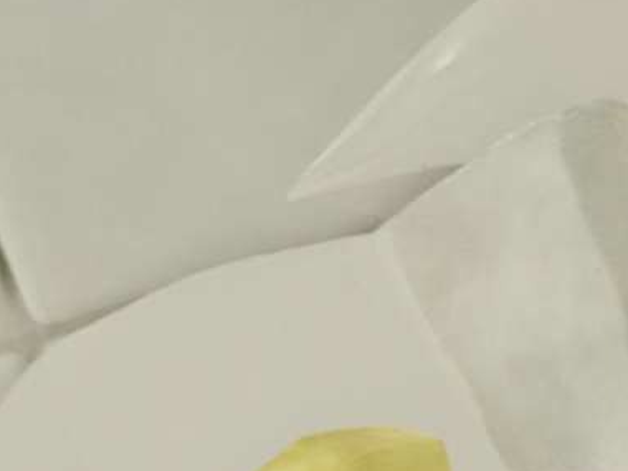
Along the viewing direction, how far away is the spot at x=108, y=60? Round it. 6 in.
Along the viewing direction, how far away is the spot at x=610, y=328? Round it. 7 in.
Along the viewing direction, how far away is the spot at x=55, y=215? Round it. 7 in.
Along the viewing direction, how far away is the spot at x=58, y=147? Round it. 7 in.
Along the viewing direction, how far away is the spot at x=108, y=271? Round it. 7 in.
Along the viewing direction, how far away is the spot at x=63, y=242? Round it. 7 in.
